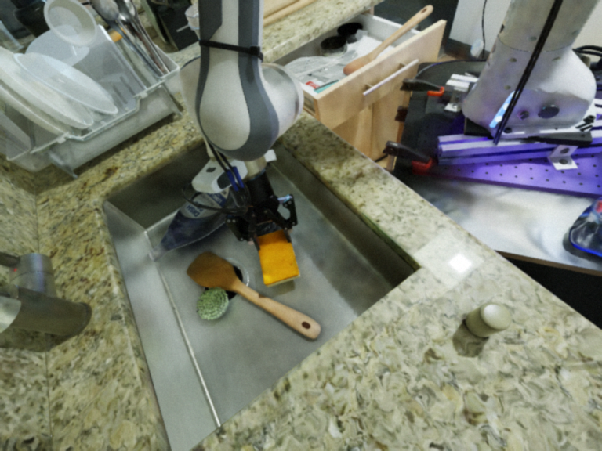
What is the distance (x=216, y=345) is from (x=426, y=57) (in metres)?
0.98

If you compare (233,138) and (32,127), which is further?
(32,127)

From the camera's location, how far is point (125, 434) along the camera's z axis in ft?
1.06

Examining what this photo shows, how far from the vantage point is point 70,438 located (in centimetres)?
33.1

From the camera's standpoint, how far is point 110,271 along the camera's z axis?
17.95 inches

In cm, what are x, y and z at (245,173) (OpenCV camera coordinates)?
(-9.0, -8.5, 43.0)

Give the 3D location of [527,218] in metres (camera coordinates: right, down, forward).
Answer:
(0.422, -0.014, 0.489)

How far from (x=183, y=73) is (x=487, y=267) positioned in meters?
0.49

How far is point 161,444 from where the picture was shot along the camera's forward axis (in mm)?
315

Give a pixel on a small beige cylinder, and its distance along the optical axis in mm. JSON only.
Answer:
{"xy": [491, 319], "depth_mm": 273}

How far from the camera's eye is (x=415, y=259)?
369 millimetres

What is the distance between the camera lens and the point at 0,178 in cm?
54.2

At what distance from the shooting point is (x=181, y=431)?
1.169 ft

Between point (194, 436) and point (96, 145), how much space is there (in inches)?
24.10

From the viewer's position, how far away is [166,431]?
1.094 ft

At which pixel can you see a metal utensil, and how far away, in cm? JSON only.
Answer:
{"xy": [114, 25], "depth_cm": 58.4}

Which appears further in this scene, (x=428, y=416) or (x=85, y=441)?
(x=85, y=441)

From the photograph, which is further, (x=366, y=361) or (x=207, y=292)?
(x=207, y=292)

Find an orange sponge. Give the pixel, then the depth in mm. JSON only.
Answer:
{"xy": [281, 261], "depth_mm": 529}

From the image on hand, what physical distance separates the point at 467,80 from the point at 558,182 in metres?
0.31
